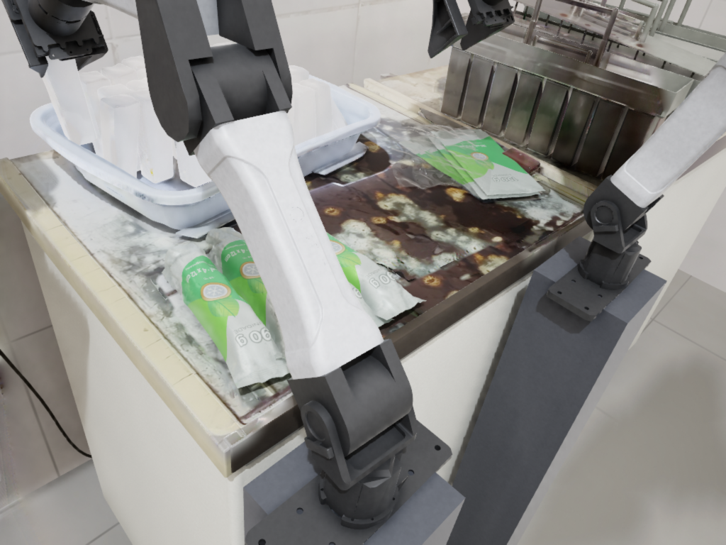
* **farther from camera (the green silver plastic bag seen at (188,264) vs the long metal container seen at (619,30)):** the long metal container
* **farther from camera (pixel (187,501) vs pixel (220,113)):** pixel (187,501)
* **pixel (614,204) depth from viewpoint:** 72.6 cm
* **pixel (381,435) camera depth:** 47.3 cm
